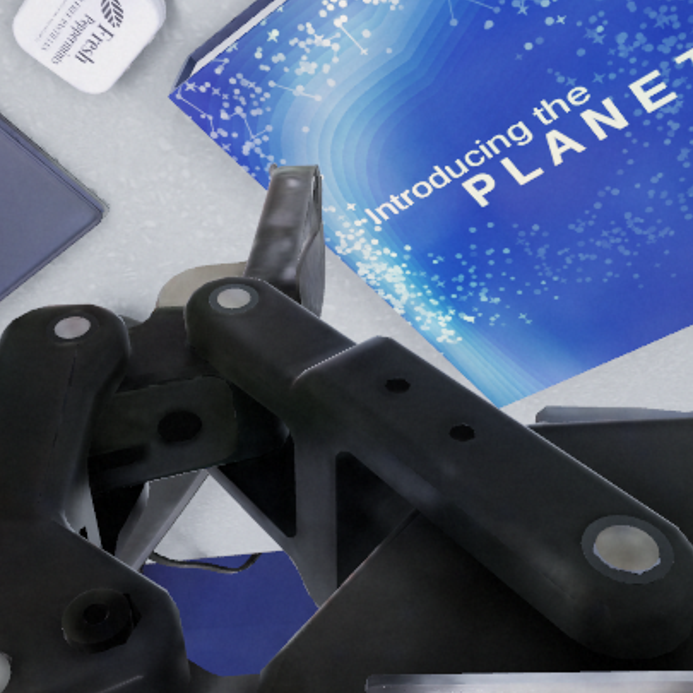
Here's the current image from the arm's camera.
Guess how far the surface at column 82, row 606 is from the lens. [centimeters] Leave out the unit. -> 7.6
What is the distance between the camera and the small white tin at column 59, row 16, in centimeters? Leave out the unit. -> 39.1
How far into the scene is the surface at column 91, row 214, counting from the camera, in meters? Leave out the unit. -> 0.478
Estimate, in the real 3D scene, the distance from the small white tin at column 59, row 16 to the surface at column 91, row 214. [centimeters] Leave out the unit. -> 11.3
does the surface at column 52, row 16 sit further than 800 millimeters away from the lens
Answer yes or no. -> no
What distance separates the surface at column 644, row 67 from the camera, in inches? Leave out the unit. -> 14.0
